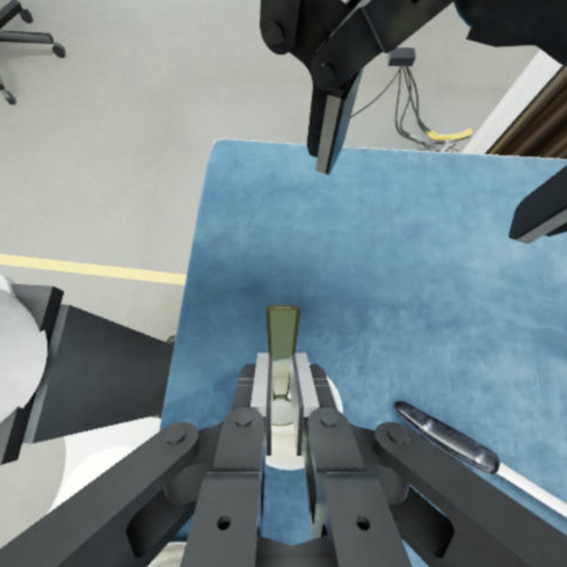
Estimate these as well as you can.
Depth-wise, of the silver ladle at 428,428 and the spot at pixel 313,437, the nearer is the spot at pixel 313,437.
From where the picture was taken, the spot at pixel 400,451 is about 6.5 cm away.
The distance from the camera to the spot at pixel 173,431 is 6.7 cm.
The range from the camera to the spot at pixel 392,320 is 27.6 cm.
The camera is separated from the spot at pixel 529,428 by 23.8 cm.
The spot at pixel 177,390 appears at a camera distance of 24.7 cm.
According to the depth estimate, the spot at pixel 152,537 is 5.9 cm from the camera.
